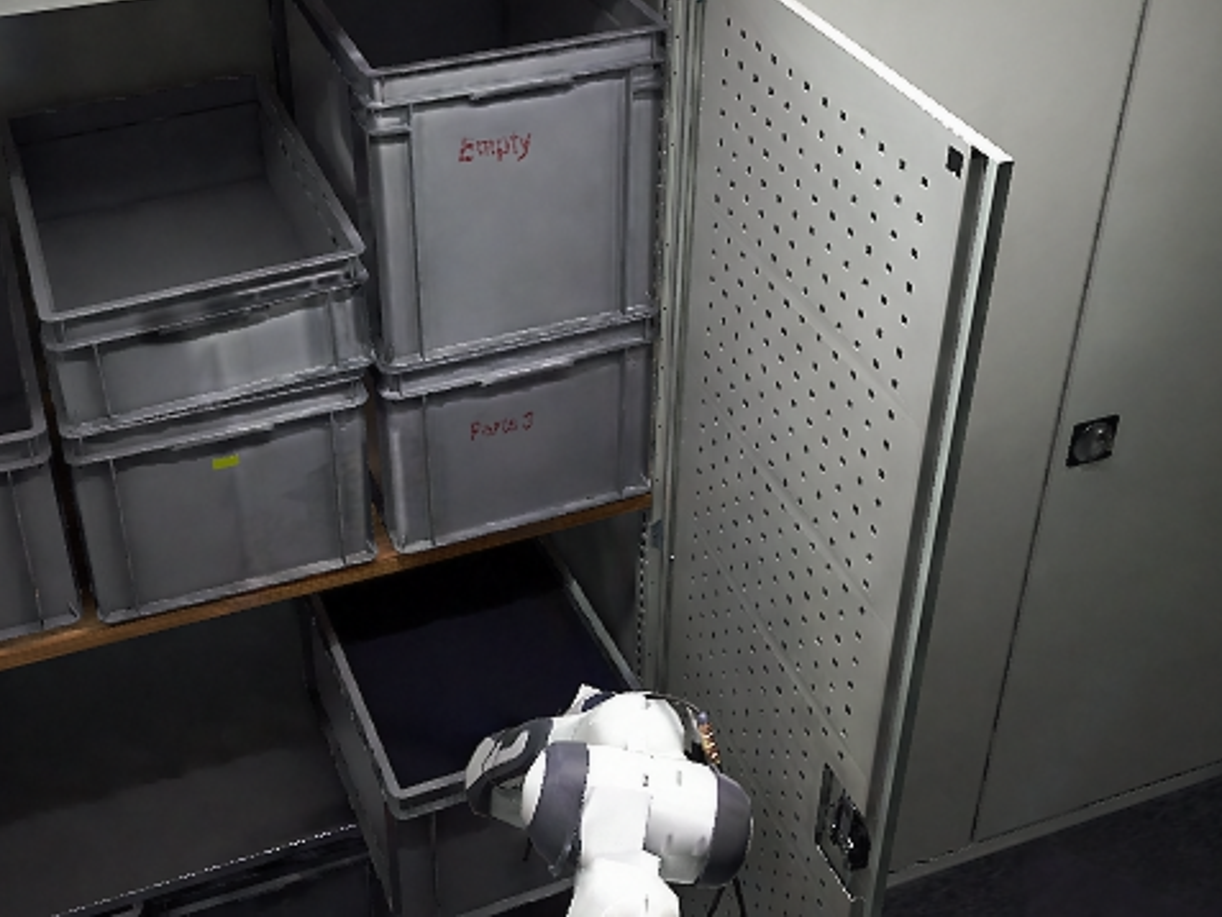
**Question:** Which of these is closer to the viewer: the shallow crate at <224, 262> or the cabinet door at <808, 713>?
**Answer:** cabinet door

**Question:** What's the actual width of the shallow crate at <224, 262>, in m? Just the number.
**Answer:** 0.40

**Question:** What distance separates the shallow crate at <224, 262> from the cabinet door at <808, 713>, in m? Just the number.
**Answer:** 1.02

